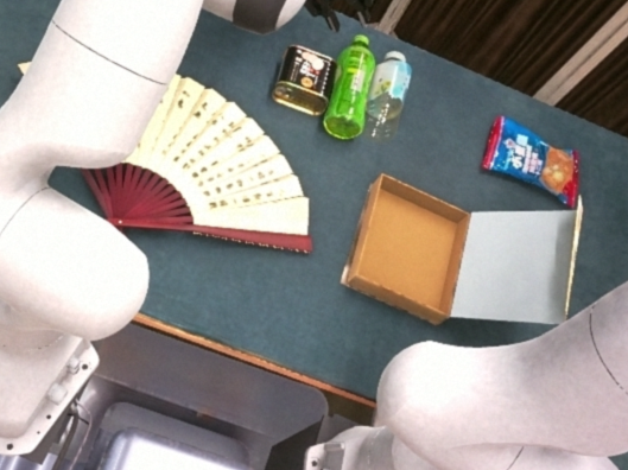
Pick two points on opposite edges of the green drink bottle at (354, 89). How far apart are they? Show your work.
Actual size ≈ 6.0 cm
Opposite edges: (333, 85), (367, 93)
Apparent size = √((367 − 333)² + (93 − 85)²) = 35 px
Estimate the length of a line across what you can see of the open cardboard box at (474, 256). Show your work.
Actual size ≈ 33.1 cm
Opposite edges: (352, 242), (573, 268)
Apparent size = √((573 − 352)² + (268 − 242)²) = 223 px
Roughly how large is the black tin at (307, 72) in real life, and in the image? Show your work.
Actual size ≈ 10.3 cm
Opposite edges: (296, 109), (314, 52)
Apparent size = √((314 − 296)² + (109 − 52)²) = 60 px
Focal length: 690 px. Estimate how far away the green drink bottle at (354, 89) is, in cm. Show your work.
Distance from the camera = focal length × actual size ÷ apparent size = 690 × 6.0 ÷ 35 = 118.3 cm
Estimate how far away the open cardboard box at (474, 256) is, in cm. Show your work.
Distance from the camera = focal length × actual size ÷ apparent size = 690 × 33.1 ÷ 223 = 102.4 cm
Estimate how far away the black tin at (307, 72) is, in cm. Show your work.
Distance from the camera = focal length × actual size ÷ apparent size = 690 × 10.3 ÷ 60 = 118.5 cm
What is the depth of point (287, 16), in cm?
63.4
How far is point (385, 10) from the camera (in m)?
2.028
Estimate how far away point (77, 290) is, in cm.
59.2
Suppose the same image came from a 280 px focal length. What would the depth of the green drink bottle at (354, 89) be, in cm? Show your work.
Distance from the camera = focal length × actual size ÷ apparent size = 280 × 6.0 ÷ 35 = 48.0 cm
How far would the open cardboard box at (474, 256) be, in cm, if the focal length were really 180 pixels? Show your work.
Distance from the camera = focal length × actual size ÷ apparent size = 180 × 33.1 ÷ 223 = 26.7 cm
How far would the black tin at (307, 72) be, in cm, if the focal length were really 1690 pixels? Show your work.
Distance from the camera = focal length × actual size ÷ apparent size = 1690 × 10.3 ÷ 60 = 290.1 cm
